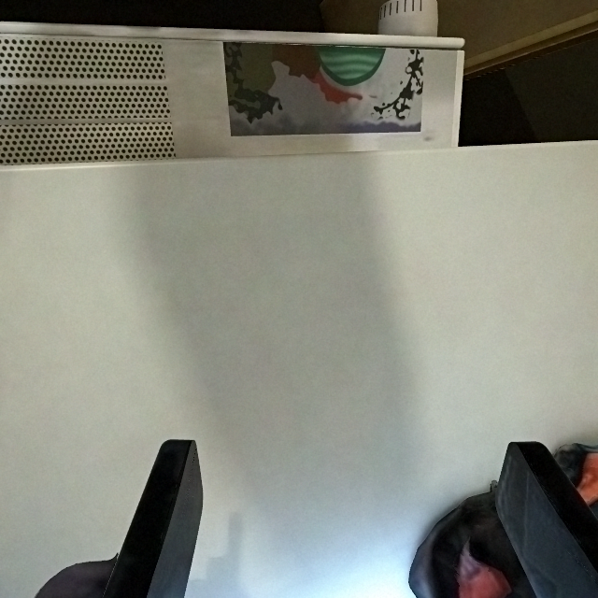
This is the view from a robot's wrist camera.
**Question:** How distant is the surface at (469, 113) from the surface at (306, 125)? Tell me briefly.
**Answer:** Around 93.2 centimetres.

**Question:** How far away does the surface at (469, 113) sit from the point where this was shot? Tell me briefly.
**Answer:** I'd say 115.6 centimetres.

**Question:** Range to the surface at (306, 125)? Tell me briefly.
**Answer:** Maybe 41.3 centimetres.

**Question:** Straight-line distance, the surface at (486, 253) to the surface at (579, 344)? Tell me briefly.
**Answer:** roughly 14.0 centimetres

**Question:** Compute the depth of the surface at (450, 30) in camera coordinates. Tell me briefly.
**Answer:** Its depth is about 63.7 centimetres.

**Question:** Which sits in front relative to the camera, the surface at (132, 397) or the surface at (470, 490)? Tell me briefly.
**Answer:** The surface at (132, 397) is nearer the lens.

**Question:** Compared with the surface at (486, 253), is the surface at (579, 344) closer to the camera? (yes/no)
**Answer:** no

